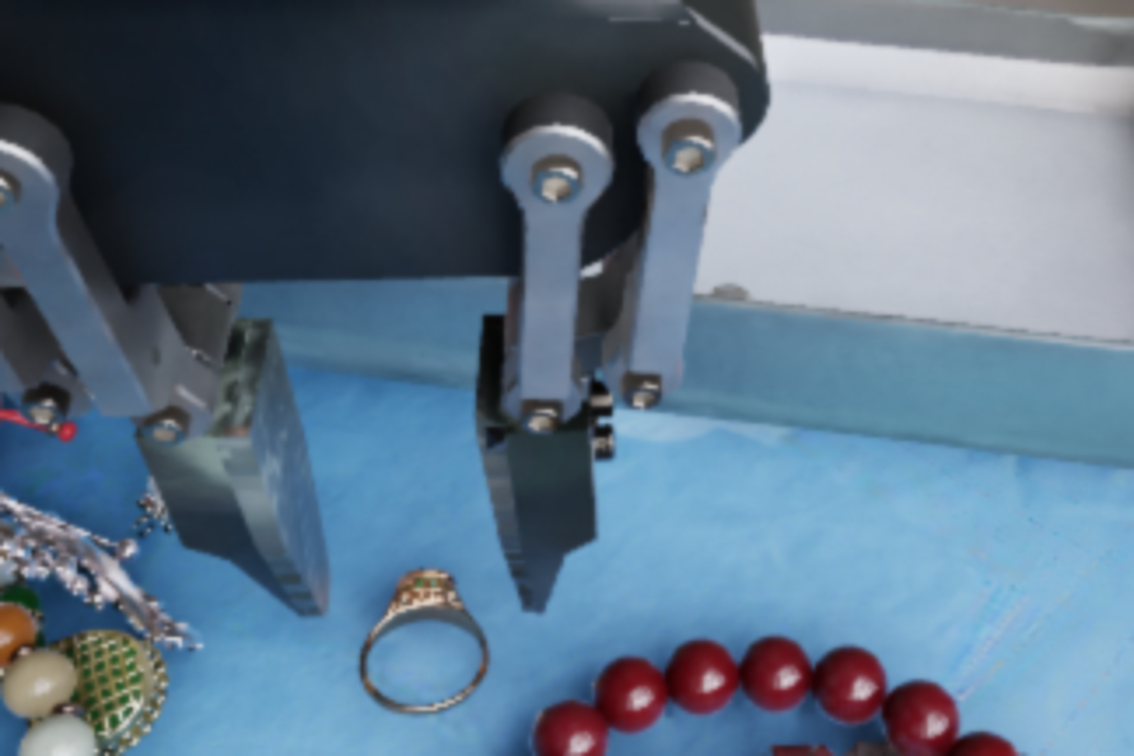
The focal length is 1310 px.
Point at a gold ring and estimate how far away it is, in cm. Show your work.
Pixel: (411, 589)
Endpoints: (394, 713), (460, 595)
Size in the image = sqrt((460 - 394)^2 + (713 - 595)^2) = 135 px
True size: about 2.4 cm
Depth = focal length * true size / size in the image = 1310 * 2.4 / 135 = 23.3 cm
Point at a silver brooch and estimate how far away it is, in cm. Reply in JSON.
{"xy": [1, 561], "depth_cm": 22.3}
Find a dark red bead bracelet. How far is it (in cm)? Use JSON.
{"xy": [575, 729], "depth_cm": 20.2}
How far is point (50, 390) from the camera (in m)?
0.153
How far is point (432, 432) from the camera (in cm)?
27.9
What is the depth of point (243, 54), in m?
0.121
